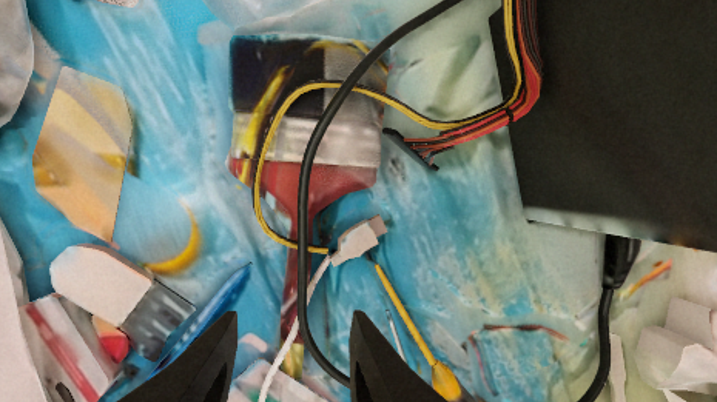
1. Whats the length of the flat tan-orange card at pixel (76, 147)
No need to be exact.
I make the flat tan-orange card at pixel (76, 147) about 10 centimeters.
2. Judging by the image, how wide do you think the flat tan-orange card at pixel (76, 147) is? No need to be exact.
Just about 6 centimeters.
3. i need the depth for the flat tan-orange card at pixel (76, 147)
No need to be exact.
Approximately 24 centimeters.
